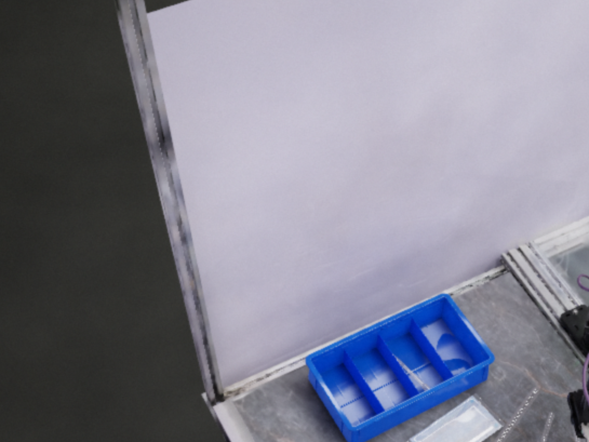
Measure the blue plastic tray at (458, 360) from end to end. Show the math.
True size: about 35.2 cm
Endpoints: (324, 404), (474, 329)
Size in pixels = sqrt((474 - 324)^2 + (404 - 329)^2) = 168 px
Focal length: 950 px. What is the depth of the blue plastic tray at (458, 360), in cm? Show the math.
Depth = focal length * true size / size in pixels = 950 * 35.2 / 168 = 199.0 cm
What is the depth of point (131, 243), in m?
3.078
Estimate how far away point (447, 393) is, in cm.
197.7
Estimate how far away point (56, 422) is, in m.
2.721
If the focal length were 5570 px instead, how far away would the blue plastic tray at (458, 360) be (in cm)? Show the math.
Depth = focal length * true size / size in pixels = 5570 * 35.2 / 168 = 1167.0 cm
